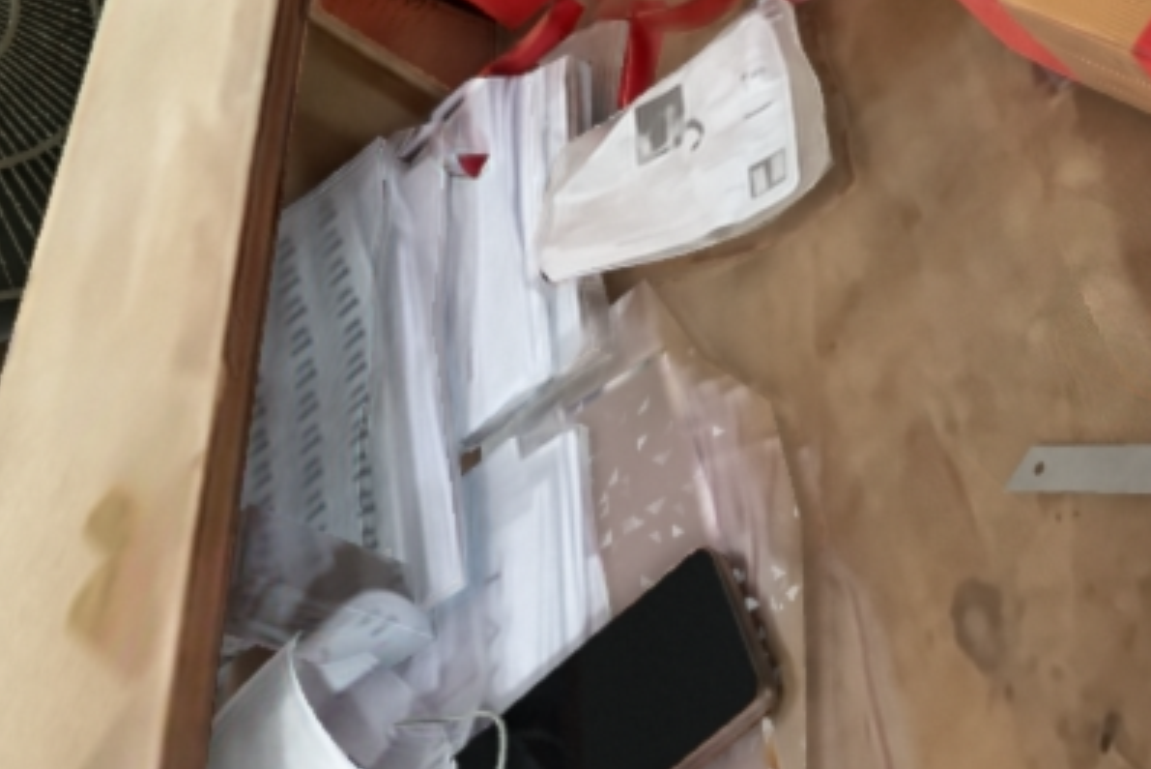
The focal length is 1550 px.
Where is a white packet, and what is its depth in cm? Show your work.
Position in the image: (674, 146)
Endpoints: (548, 275), (814, 72)
Span in pixels = √((814 - 548)² + (275 - 72)²) = 335 px
Physical span ≈ 16.0 cm
Depth = focal length × physical span / span in pixels = 1550 × 16.0 / 335 = 74.0 cm
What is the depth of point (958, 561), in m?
0.568
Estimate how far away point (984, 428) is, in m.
0.586
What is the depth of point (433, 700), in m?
0.698
